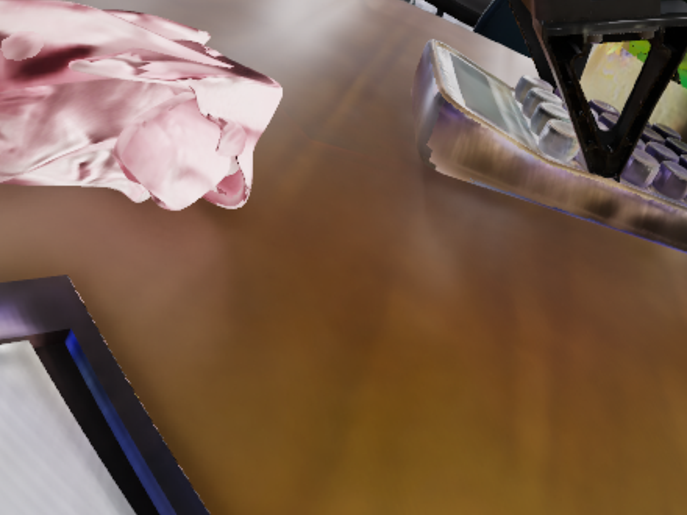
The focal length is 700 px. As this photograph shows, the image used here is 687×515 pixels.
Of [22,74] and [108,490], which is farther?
[22,74]

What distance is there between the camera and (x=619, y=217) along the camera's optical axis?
0.282 metres

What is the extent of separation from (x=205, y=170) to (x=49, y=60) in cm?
6.1

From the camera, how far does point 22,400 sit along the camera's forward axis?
123 mm

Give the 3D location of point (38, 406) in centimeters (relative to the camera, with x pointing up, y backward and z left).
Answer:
(-3.1, -12.4, 5.7)

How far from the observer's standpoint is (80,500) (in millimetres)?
113

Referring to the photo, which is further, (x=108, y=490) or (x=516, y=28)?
(x=516, y=28)

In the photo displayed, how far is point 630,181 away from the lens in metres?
0.285

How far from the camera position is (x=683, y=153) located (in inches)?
12.52

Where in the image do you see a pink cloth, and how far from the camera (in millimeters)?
(183, 134), 193 millimeters

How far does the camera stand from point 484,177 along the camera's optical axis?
0.277 m

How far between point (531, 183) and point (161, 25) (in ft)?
0.519

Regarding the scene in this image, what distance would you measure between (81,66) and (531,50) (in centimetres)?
23.3

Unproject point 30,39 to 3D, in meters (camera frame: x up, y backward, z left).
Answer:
(0.062, -0.178, 0.090)

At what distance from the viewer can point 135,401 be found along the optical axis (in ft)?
0.443

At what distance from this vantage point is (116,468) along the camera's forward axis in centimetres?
12.5

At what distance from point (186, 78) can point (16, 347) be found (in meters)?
0.089
